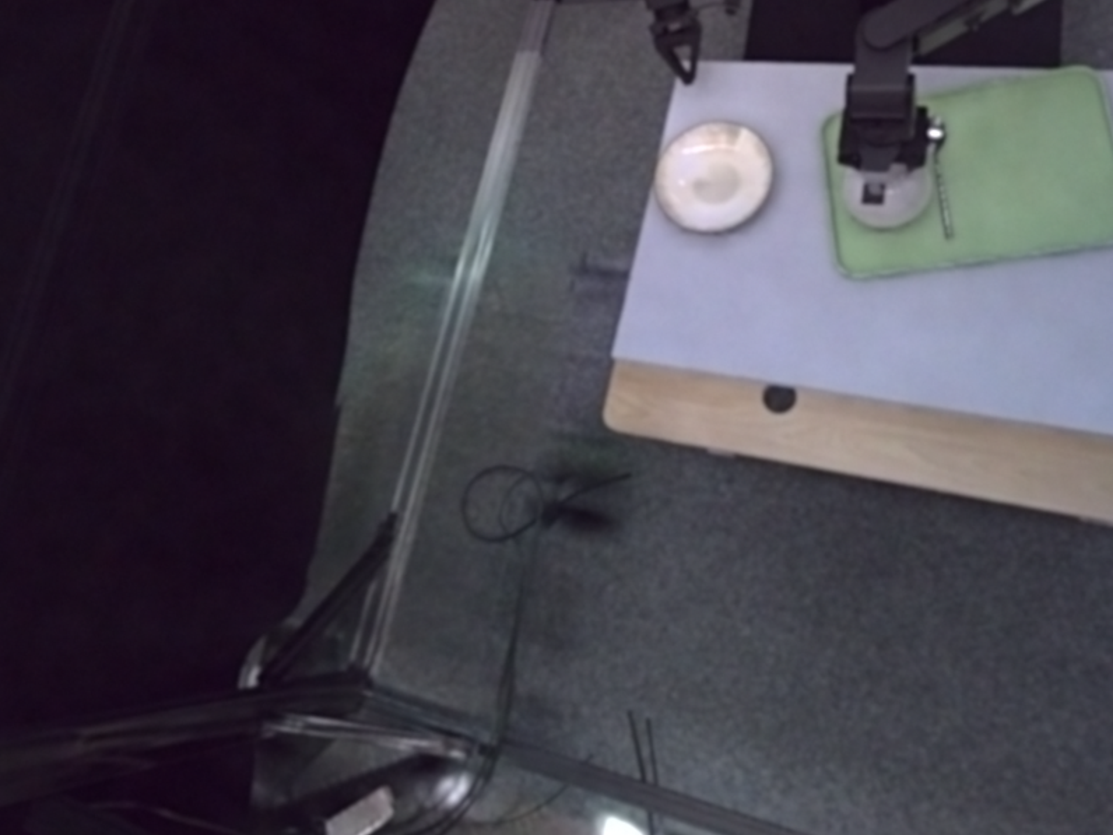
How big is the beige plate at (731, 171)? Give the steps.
Physical size ≈ 17.9 cm
Opposite edges: (654, 177), (772, 177)
Size in pixels = 772 - 654 = 118 px
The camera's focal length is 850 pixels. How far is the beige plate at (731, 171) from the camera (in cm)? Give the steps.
Depth = focal length · physical size / size in pixels = 850 · 17.9 / 118 = 128.9 cm
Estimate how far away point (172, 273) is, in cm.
168.1
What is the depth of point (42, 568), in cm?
140.3
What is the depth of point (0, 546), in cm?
134.9
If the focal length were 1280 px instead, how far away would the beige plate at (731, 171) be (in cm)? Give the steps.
Depth = focal length · physical size / size in pixels = 1280 · 17.9 / 118 = 194.2 cm
